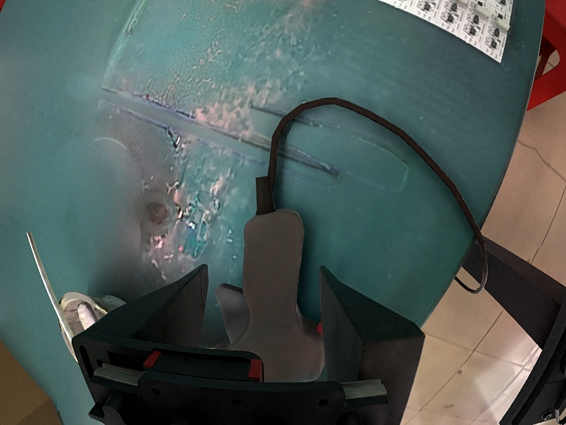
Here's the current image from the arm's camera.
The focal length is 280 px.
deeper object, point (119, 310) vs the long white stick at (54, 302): the long white stick at (54, 302)
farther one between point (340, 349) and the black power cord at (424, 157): the black power cord at (424, 157)
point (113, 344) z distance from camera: 64 mm
